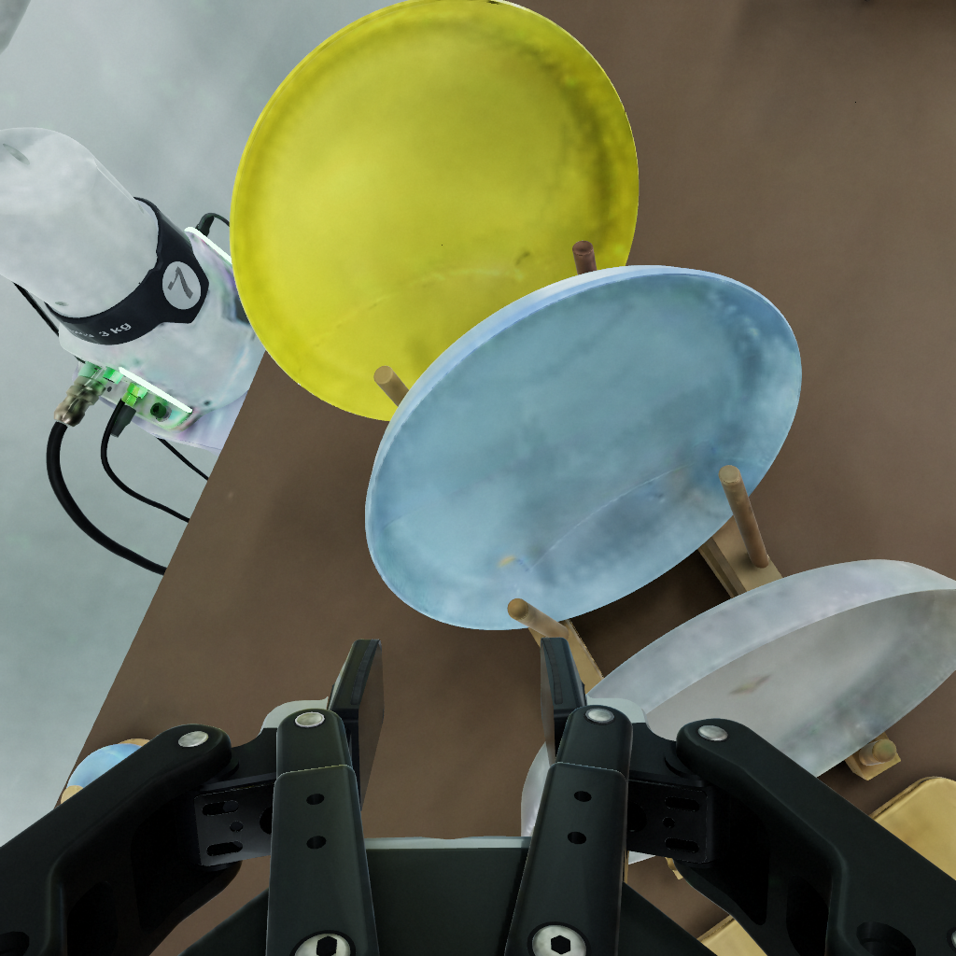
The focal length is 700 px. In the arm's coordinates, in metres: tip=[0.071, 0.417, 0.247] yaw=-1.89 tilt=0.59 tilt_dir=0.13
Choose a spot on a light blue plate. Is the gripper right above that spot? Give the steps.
Light blue plate: at (615, 373)
Going straight down, the gripper lands at: (571, 699)
Offset right in the picture: about 0.039 m
Offset up in the picture: about 0.114 m
Picture right, in the arm's axes = (cos(yaw), sin(yaw)) = (cos(-1.89), sin(-1.89)) = (-0.314, -0.949)
Picture up, in the arm's axes = (-sin(yaw), cos(yaw)) = (0.949, -0.314)
Move = offset right * picture right + offset up * picture up = 0.039 * (-0.314, -0.949) + 0.114 * (0.949, -0.314) = (0.096, -0.073) m
Goal = tip + move = (0.071, 0.417) + (0.096, -0.073) = (0.167, 0.344) m
Distance to move = sqrt(0.096^2 + (-0.073)^2) = 0.121 m
Lined up (within 0.02 m)? 0.121 >= 0.02, so no
